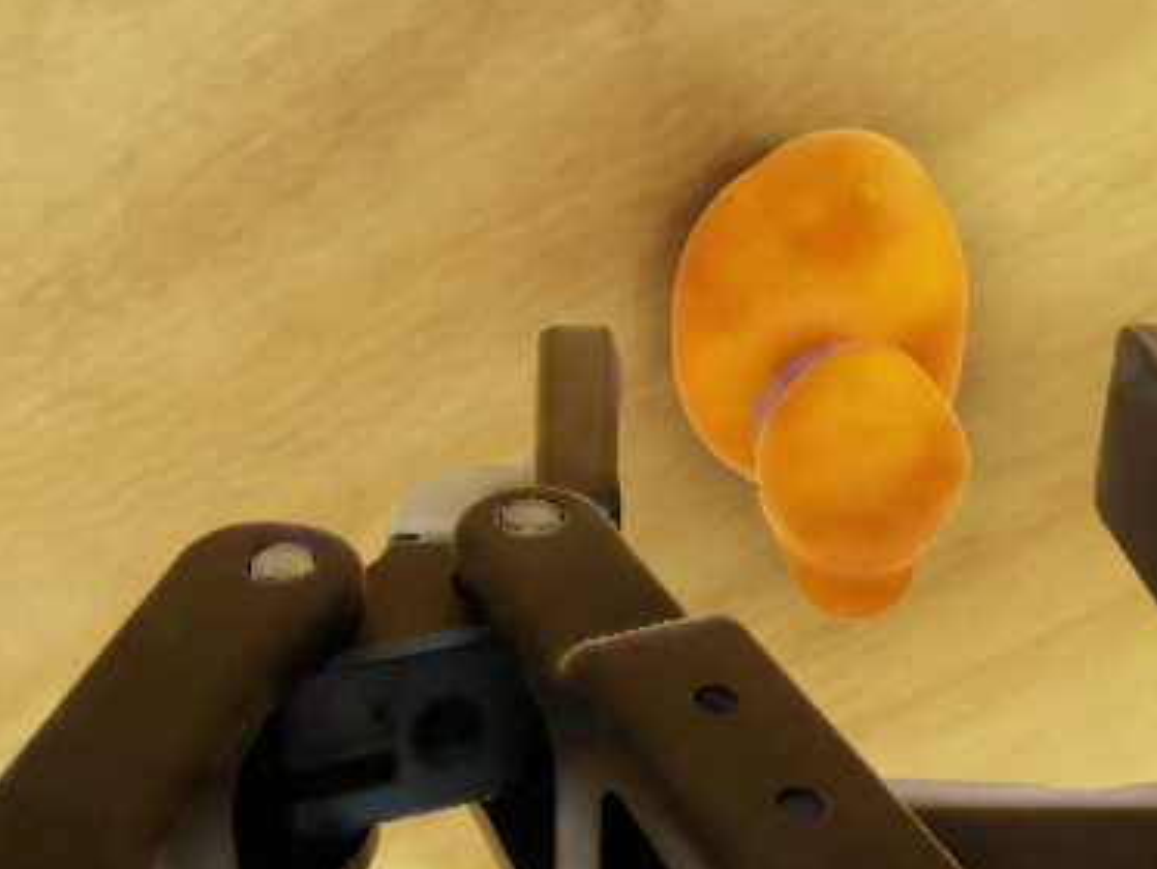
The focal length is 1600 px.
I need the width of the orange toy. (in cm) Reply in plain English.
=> Somewhere near 3.6 cm.
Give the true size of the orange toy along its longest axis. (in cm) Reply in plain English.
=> Around 5.7 cm long.
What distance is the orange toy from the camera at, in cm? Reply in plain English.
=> The orange toy sits about 19.3 cm away.
